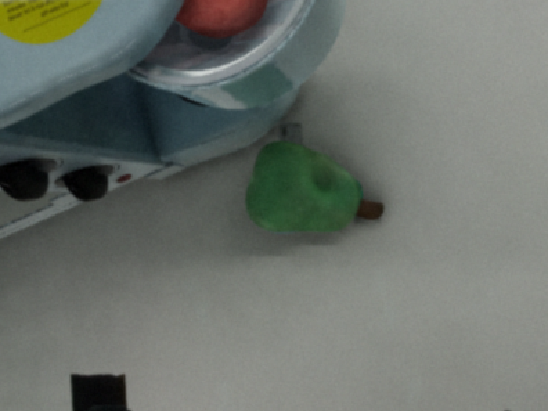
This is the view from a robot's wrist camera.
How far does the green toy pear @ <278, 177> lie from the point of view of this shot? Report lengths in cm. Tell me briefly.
That's 34.7 cm.
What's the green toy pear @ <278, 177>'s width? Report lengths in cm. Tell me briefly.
Maybe 5.4 cm.
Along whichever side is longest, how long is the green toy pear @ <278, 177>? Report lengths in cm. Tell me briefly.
9.4 cm end to end.
